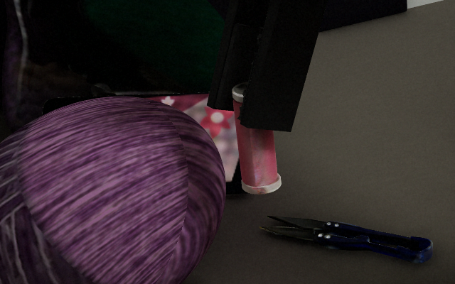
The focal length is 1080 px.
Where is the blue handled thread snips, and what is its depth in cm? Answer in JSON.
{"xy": [305, 231], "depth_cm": 70.1}
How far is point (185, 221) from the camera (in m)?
0.594
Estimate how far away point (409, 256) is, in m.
0.662
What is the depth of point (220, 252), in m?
0.695
